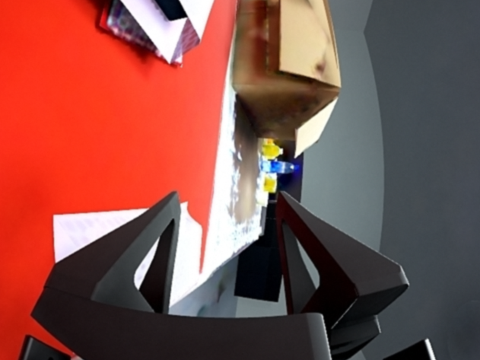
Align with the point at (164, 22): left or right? left
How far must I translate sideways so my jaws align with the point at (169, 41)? left 64 mm
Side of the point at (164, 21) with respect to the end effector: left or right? left
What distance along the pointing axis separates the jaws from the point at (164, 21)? 157 mm
